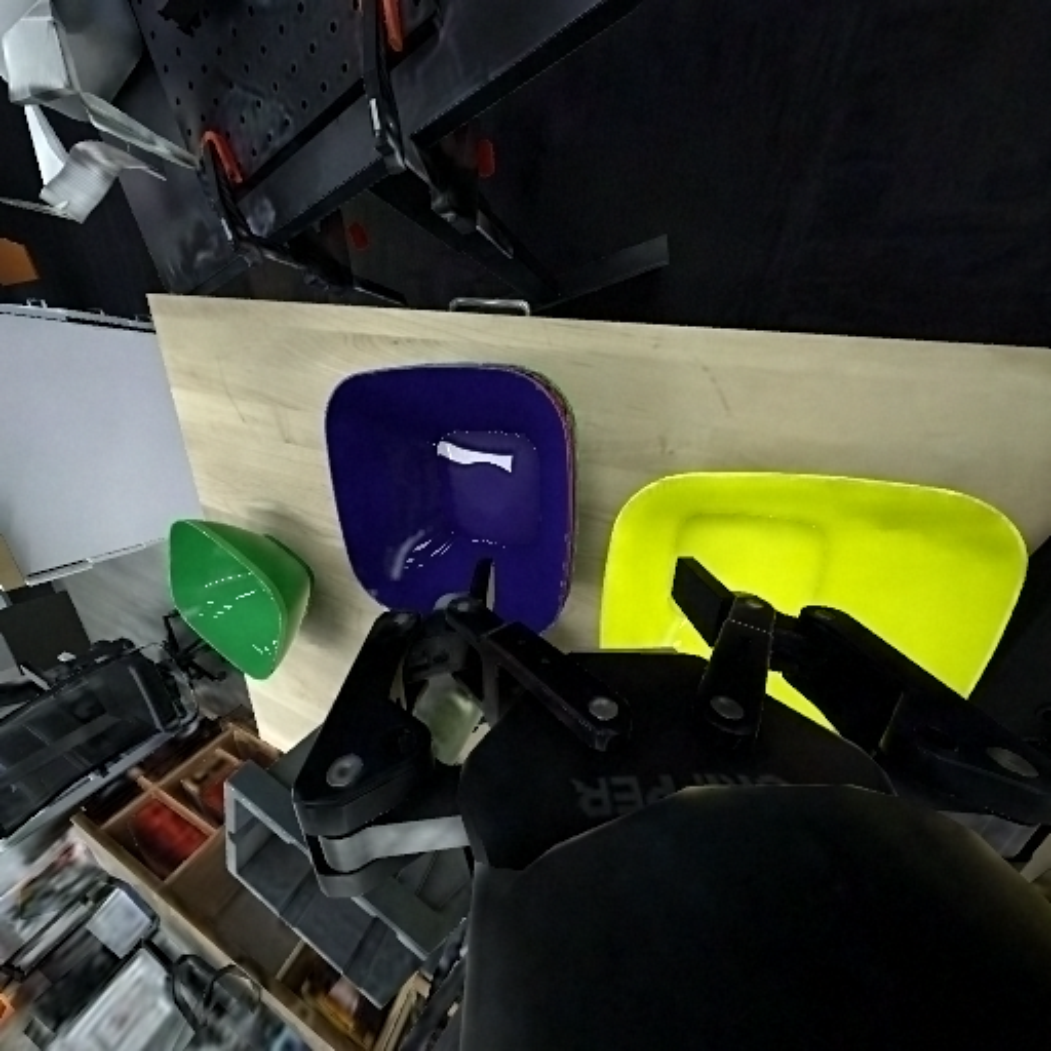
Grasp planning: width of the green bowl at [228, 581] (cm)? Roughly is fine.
20 cm
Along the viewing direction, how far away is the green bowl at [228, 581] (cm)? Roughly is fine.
52 cm
